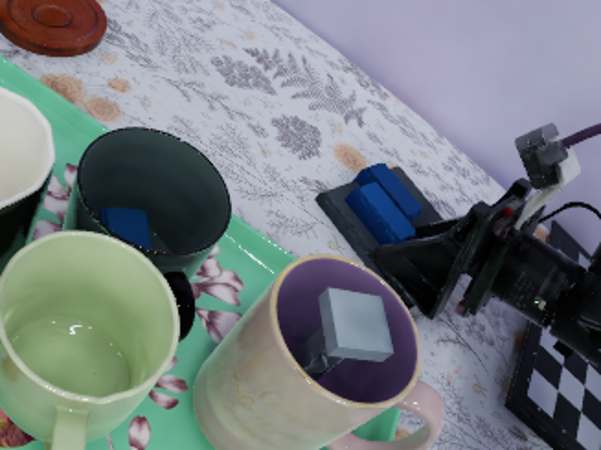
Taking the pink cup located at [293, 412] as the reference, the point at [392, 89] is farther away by 46.5 cm.
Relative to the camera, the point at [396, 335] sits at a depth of 31.2 cm.
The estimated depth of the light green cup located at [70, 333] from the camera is 32.1 cm.
